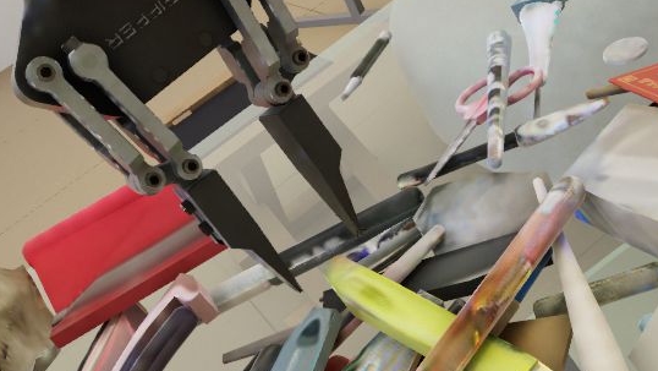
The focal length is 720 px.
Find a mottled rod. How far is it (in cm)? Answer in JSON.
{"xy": [445, 363], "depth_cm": 22.2}
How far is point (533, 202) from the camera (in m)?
0.303
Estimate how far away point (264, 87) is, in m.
0.258
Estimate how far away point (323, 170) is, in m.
0.269
